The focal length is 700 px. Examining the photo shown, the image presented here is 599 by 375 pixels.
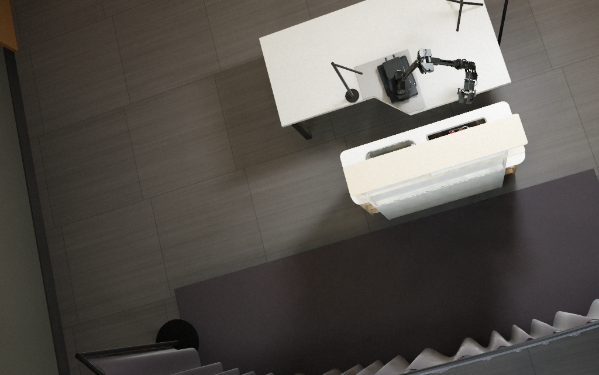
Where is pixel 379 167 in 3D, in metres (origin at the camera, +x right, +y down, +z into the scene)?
(0.325, -0.082, 2.867)

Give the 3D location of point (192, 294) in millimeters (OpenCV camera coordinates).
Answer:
(-607, 604, 3984)

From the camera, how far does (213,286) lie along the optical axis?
3961 millimetres

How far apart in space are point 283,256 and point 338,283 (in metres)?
0.345

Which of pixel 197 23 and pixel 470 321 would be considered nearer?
pixel 470 321

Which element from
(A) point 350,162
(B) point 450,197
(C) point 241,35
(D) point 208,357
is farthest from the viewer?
(C) point 241,35

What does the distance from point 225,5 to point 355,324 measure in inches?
79.67

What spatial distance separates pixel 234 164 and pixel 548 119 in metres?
1.732

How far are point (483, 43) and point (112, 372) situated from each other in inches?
89.14

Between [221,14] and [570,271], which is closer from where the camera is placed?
[570,271]

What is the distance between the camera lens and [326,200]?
388.6 cm

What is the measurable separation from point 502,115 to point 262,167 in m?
1.415

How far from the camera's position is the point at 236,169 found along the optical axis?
404.4 cm

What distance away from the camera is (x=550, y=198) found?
3.595m

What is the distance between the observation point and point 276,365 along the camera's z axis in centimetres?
380.4

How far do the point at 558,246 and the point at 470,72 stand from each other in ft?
3.413

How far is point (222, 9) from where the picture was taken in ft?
13.864

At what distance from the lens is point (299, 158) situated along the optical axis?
155.94 inches

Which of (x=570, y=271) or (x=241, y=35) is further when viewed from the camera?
(x=241, y=35)

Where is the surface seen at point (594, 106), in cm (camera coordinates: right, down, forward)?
(151.4, -41.6, 361.9)

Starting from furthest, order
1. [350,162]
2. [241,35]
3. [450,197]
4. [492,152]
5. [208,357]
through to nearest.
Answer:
1. [241,35]
2. [208,357]
3. [450,197]
4. [350,162]
5. [492,152]

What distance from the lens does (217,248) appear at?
13.113 feet

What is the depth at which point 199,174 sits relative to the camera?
4.095 metres
